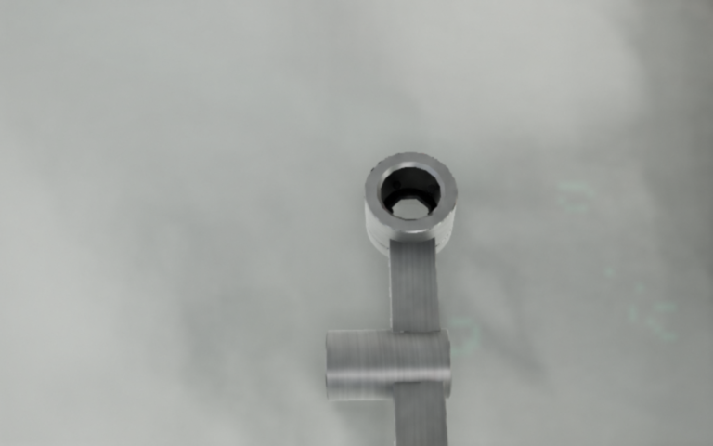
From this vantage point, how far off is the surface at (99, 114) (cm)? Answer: 26.4 cm
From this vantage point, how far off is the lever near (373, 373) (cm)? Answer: 17.4 cm
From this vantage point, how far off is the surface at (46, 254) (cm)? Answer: 24.4 cm
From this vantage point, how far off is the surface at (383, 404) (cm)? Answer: 22.5 cm
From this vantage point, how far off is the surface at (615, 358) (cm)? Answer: 23.0 cm
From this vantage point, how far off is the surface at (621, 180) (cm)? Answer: 25.3 cm
